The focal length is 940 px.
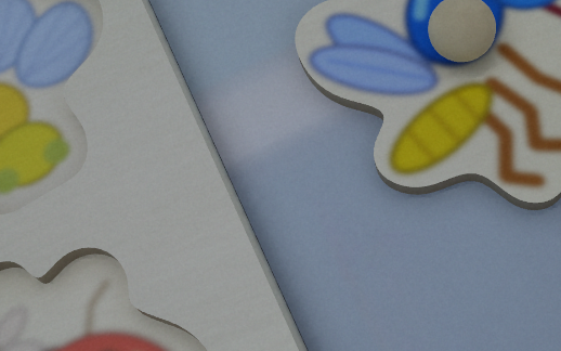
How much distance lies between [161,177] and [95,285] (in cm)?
2.2

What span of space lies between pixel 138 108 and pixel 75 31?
0.088 ft

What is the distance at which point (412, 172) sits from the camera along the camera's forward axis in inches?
6.56

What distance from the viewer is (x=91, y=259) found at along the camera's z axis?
0.171 m

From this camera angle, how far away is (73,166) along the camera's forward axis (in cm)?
17.9

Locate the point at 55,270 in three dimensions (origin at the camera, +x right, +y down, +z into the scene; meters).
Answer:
(-0.040, 0.017, 0.169)

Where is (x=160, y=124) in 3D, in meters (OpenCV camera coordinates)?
(-0.022, -0.010, 0.176)

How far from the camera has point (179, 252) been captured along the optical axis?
164mm

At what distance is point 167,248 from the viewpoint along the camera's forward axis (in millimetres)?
165

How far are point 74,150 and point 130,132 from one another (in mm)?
13

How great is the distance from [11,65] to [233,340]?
0.253 feet

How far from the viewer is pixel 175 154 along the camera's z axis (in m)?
0.173

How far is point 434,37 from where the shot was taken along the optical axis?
167mm

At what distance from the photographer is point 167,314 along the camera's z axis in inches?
6.30

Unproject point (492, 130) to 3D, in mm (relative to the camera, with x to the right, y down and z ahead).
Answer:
(38, -8, 167)

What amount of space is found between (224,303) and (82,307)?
27 mm

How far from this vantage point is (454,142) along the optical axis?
0.549 ft

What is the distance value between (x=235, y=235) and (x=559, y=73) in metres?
0.065
